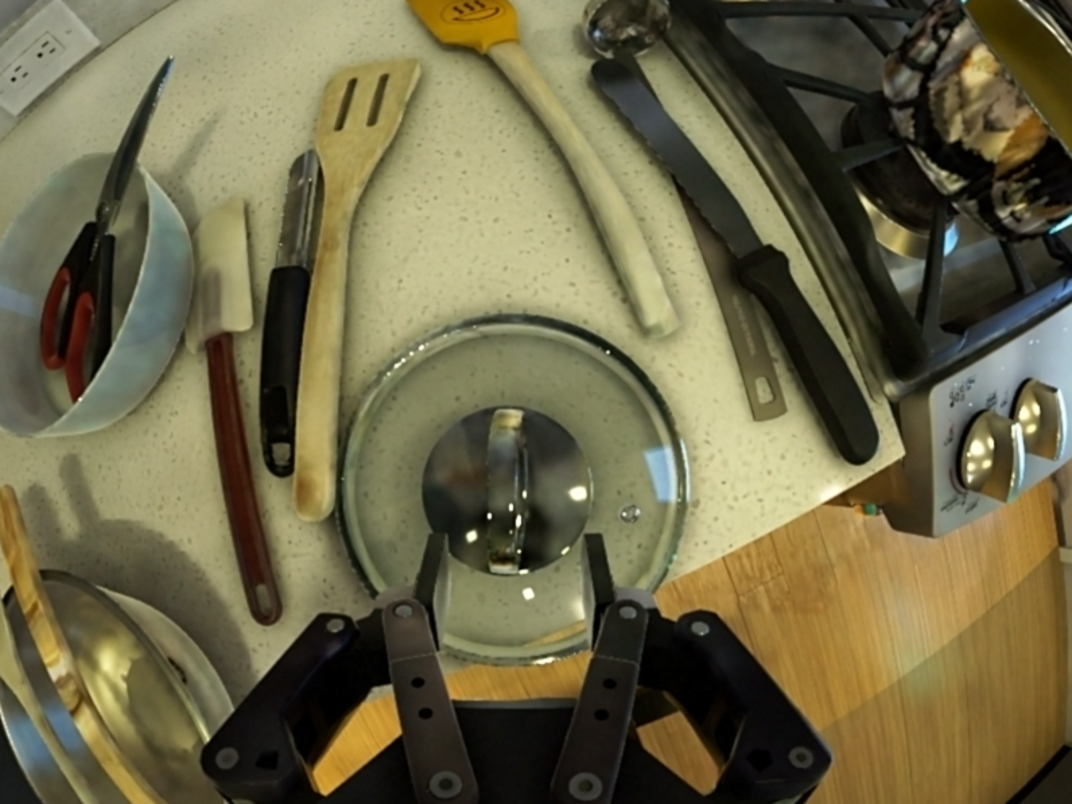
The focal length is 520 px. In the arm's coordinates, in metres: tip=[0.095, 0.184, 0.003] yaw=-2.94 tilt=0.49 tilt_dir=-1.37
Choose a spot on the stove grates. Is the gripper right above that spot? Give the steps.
Stove grates: pixel (921, 341)
Where the gripper would land: (519, 541)
Offset right in the picture ≈ 0.214 m
Offset up in the picture ≈ 0.099 m
Picture right, in the arm's axes = (cos(yaw), sin(yaw)) = (cos(-2.94), sin(-2.94)) = (-0.980, -0.200)
Picture up, in the arm's axes = (-sin(yaw), cos(yaw)) = (0.200, -0.980)
Move = offset right × picture right + offset up × picture up = 0.214 × (-0.980, -0.200) + 0.099 × (0.200, -0.980) = (-0.190, -0.140) m
New position = tip + move = (0.095, 0.184) + (-0.190, -0.140) = (-0.095, 0.044) m
Distance to move = √((-0.190)² + (-0.140)²) = 0.236 m
Lined up (within 0.02 m)? 0.236 ≥ 0.02, so no
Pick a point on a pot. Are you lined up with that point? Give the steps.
Pot: pixel (991, 139)
Where the gripper would land: (519, 541)
Offset right in the picture ≈ 0.243 m
Offset up in the picture ≈ 0.200 m
Picture right, in the arm's axes = (cos(yaw), sin(yaw)) = (cos(-2.94), sin(-2.94)) = (-0.980, -0.200)
Picture up, in the arm's axes = (-sin(yaw), cos(yaw)) = (0.200, -0.980)
Move = offset right × picture right + offset up × picture up = 0.243 × (-0.980, -0.200) + 0.200 × (0.200, -0.980) = (-0.198, -0.245) m
New position = tip + move = (0.095, 0.184) + (-0.198, -0.245) = (-0.103, -0.061) m
Distance to move = √((-0.198)² + (-0.245)²) = 0.315 m
Lined up (within 0.02 m)? 0.315 ≥ 0.02, so no
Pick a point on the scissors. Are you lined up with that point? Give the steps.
Scissors: pixel (98, 292)
Where the gripper would land: (519, 541)
Offset right in the picture ≈ -0.239 m
Offset up in the picture ≈ 0.132 m
Picture right, in the arm's axes = (cos(yaw), sin(yaw)) = (cos(-2.94), sin(-2.94)) = (-0.980, -0.200)
Picture up, in the arm's axes = (-sin(yaw), cos(yaw)) = (0.200, -0.980)
Move = offset right × picture right + offset up × picture up = -0.239 × (-0.980, -0.200) + 0.132 × (0.200, -0.980) = (0.261, -0.082) m
New position = tip + move = (0.095, 0.184) + (0.261, -0.082) = (0.356, 0.102) m
Distance to move = √(0.261² + (-0.082)²) = 0.274 m
Lined up (within 0.02 m)? 0.274 ≥ 0.02, so no
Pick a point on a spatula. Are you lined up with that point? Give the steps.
Spatula: pixel (496, 30)
Where the gripper would land: (519, 541)
Offset right in the picture ≈ -0.016 m
Offset up in the picture ≈ 0.310 m
Picture right, in the arm's axes = (cos(yaw), sin(yaw)) = (cos(-2.94), sin(-2.94)) = (-0.980, -0.200)
Picture up, in the arm's axes = (-sin(yaw), cos(yaw)) = (0.200, -0.980)
Move = offset right × picture right + offset up × picture up = -0.016 × (-0.980, -0.200) + 0.310 × (0.200, -0.980) = (0.078, -0.301) m
New position = tip + move = (0.095, 0.184) + (0.078, -0.301) = (0.173, -0.117) m
Distance to move = √(0.078² + (-0.301)²) = 0.311 m
Lined up (within 0.02 m)? 0.311 ≥ 0.02, so no
